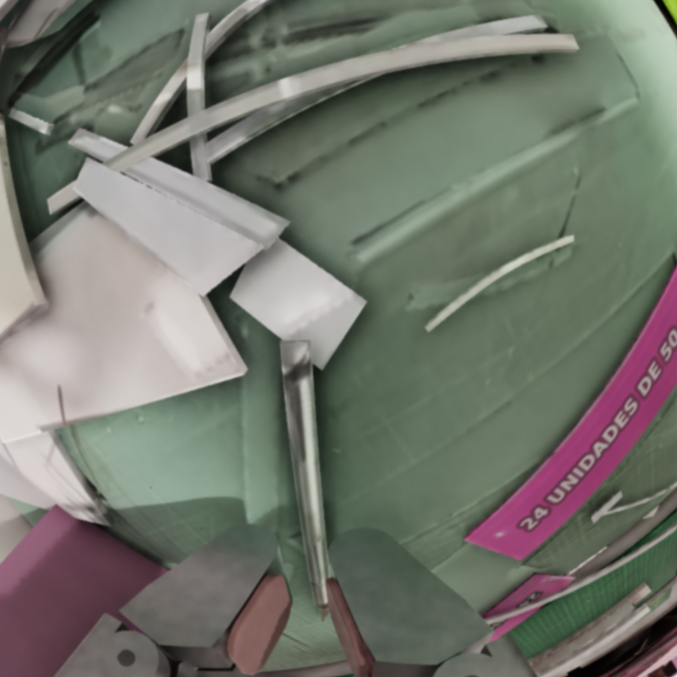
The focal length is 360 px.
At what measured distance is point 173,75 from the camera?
0.275 feet

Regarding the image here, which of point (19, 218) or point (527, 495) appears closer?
point (19, 218)

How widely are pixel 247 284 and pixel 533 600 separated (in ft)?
0.775

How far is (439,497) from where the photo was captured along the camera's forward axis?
0.418 feet

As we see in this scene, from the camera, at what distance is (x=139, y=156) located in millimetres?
84

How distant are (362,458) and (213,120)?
118mm

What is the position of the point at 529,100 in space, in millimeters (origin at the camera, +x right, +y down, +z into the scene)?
(62, -77, 85)

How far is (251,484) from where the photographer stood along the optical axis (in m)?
0.126

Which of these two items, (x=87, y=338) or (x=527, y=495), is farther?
(x=527, y=495)

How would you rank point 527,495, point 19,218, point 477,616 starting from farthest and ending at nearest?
point 527,495
point 19,218
point 477,616

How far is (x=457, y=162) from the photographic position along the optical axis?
93 mm

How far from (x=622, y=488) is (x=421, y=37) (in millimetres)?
218

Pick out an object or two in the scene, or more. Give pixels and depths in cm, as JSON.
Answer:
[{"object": "white strip", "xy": [602, 616], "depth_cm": 17.5}, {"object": "silver craft knife", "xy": [302, 410], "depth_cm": 10.5}]

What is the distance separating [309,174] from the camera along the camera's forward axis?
95mm

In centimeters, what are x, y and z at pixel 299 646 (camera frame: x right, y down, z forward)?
(-2.7, 20.0, 16.9)

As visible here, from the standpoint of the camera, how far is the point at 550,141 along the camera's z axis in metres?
0.089

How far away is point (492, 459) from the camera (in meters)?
0.122

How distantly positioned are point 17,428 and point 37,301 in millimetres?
76
